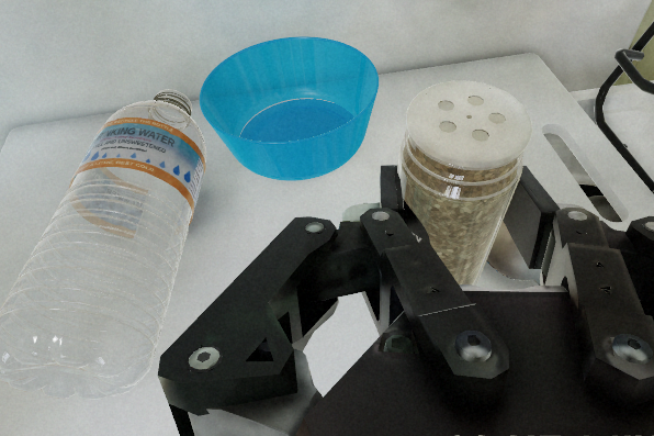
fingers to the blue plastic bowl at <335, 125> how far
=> 0.187 meters in a straight line.
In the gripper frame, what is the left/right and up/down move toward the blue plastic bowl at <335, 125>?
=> The alignment correction needed for the blue plastic bowl at <335, 125> in the end effector's frame is 0.058 meters to the left and 0.033 meters down.
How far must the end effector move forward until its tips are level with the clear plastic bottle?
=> Approx. 0.026 meters.
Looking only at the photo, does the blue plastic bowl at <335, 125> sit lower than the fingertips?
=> No.
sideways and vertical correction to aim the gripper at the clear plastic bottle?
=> The offset is 0.145 meters to the left and 0.038 meters down.
